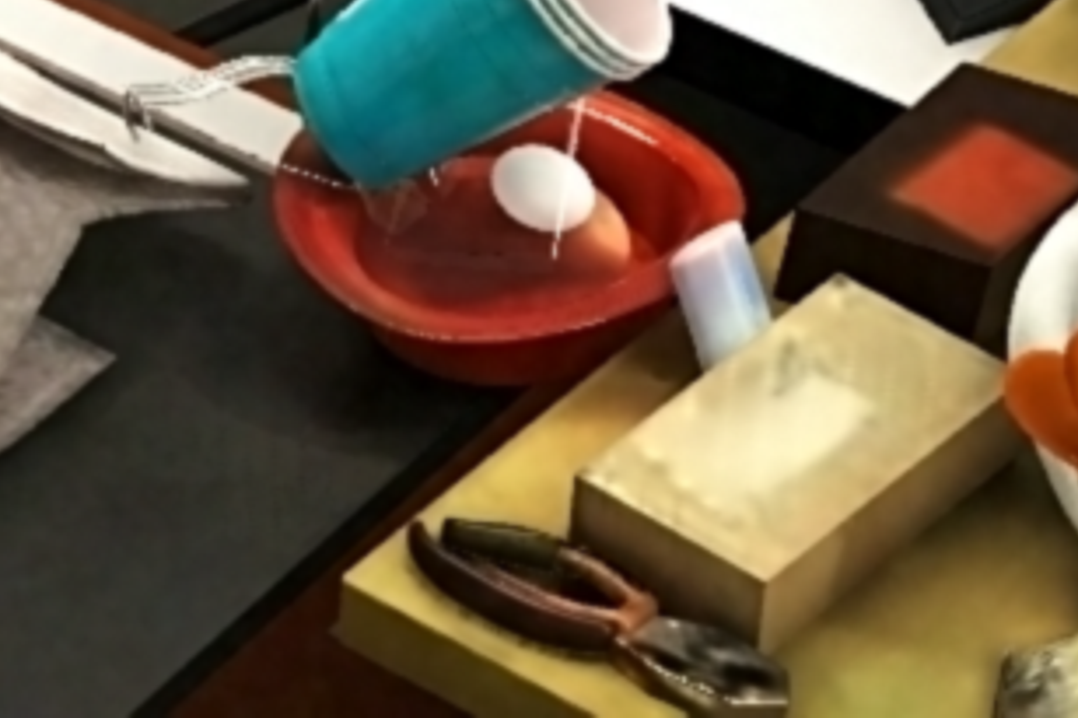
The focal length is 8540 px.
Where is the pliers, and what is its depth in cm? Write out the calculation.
Pixel: (663, 663)
Opposite edges: (406, 527), (790, 700)
Size in pixels = √((790 - 406)² + (700 - 527)²) = 421 px
True size ≈ 15.9 cm
Depth = focal length × true size / size in pixels = 8540 × 15.9 / 421 = 322.5 cm
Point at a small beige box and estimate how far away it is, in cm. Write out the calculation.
Pixel: (757, 509)
Opposite edges: (716, 364), (878, 567)
Size in pixels = √((878 - 716)² + (567 - 364)²) = 260 px
True size ≈ 9.5 cm
Depth = focal length × true size / size in pixels = 8540 × 9.5 / 260 = 312.0 cm
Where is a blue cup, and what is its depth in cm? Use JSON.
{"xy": [582, 1], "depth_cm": 321.0}
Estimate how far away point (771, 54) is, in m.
3.52
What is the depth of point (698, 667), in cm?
302.6
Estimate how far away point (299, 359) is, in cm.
321.3
